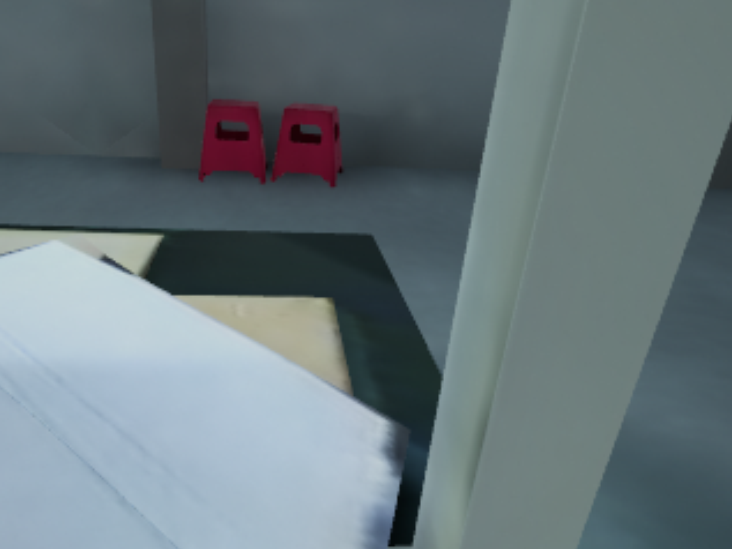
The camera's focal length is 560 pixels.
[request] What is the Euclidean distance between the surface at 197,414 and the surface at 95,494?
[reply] 6.3 cm.
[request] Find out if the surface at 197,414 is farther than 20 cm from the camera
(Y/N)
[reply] Y.
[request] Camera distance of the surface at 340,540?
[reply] 21.9 cm.
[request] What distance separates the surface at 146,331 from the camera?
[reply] 34.8 cm.
